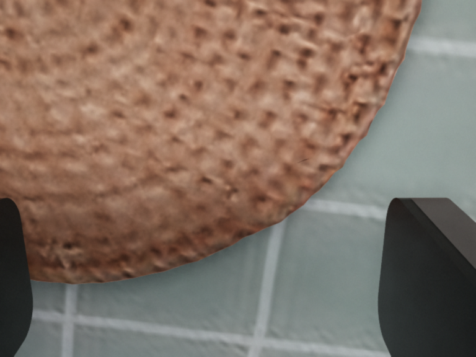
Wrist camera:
[INFO] approach-axis distance from the fingertips to the spot at pixel [49, 229]: 4 cm
[INFO] approach-axis distance from the fingertips to the spot at pixel [35, 191]: 4 cm
[INFO] approach-axis distance from the fingertips to the spot at pixel [315, 110]: 4 cm
